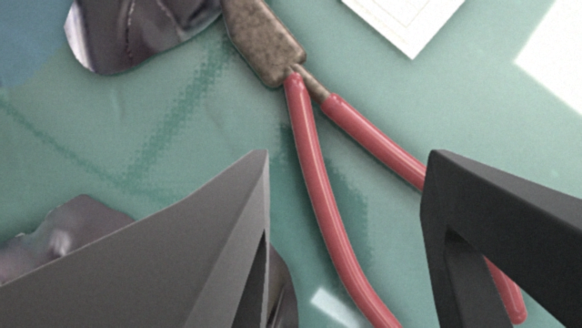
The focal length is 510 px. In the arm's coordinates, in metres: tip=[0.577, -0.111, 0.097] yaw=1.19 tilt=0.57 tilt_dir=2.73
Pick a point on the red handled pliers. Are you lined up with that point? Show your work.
Red handled pliers: at (279, 56)
Spot straight below the gripper: (313, 171)
Error right in the image ~ -0.013 m
Error up in the image ~ 0.042 m
Image right, in the arm's axes = (cos(yaw), sin(yaw)) = (cos(1.19), sin(1.19)) = (0.372, 0.928)
Image up, in the arm's axes = (-sin(yaw), cos(yaw)) = (-0.928, 0.372)
Move = error right * image right + error up * image up = -0.013 * (0.372, 0.928) + 0.042 * (-0.928, 0.372) = (-0.044, 0.004) m
Target = tip + move = (0.577, -0.111) + (-0.044, 0.004) = (0.533, -0.107) m
Length of the move = sqrt((-0.044)**2 + 0.004**2) = 0.044 m
Lined up (within 0.02 m)? 0.044 >= 0.02, so no
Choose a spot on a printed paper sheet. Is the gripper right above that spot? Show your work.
Printed paper sheet: at (426, 37)
Spot straight below the gripper: (313, 171)
Error right in the image ~ 0.042 m
Error up in the image ~ 0.050 m
Image right, in the arm's axes = (cos(yaw), sin(yaw)) = (cos(1.19), sin(1.19)) = (0.372, 0.928)
Image up, in the arm's axes = (-sin(yaw), cos(yaw)) = (-0.928, 0.372)
Move = error right * image right + error up * image up = 0.042 * (0.372, 0.928) + 0.050 * (-0.928, 0.372) = (-0.031, 0.058) m
Target = tip + move = (0.577, -0.111) + (-0.031, 0.058) = (0.546, -0.053) m
Length of the move = sqrt((-0.031)**2 + 0.058**2) = 0.066 m
Lined up (within 0.02 m)? 0.066 >= 0.02, so no
